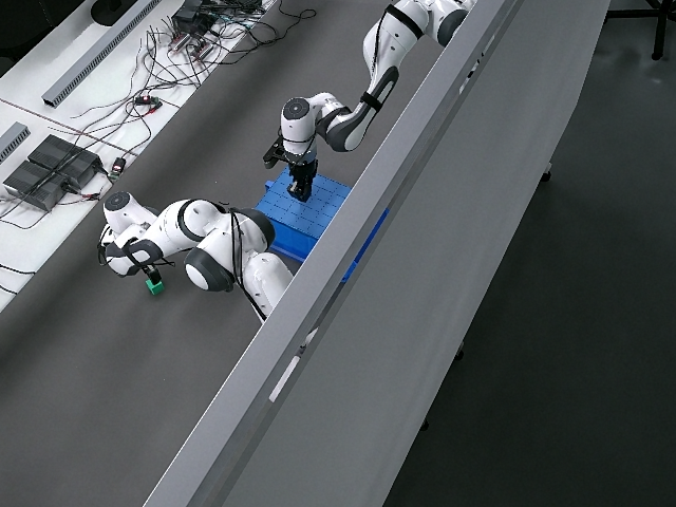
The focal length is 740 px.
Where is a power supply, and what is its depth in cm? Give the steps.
Location: (19, 186)
Edge pixels: (9, 194), (37, 165)
Span in pixels = sqrt((37 - 9)^2 + (194 - 165)^2) = 40 px
True span: about 13.2 cm
Depth = focal length * true span / span in pixels = 740 * 13.2 / 40 = 244.2 cm
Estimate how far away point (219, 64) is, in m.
2.78
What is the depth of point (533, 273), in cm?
310.1
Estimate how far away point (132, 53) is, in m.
2.84
